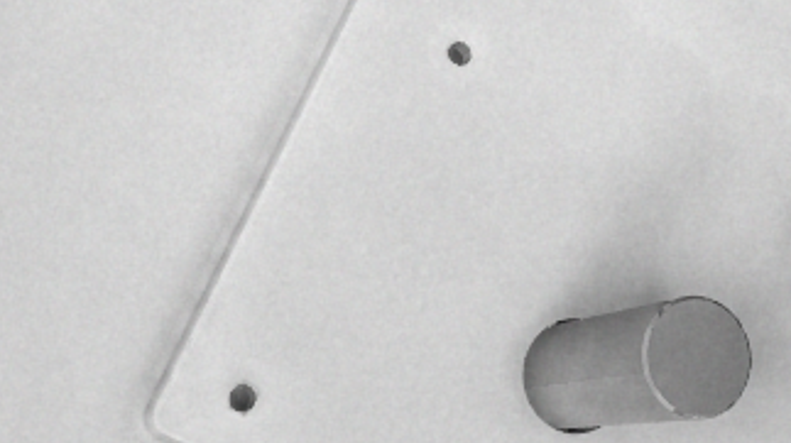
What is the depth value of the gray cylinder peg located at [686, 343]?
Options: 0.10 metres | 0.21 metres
0.21 metres
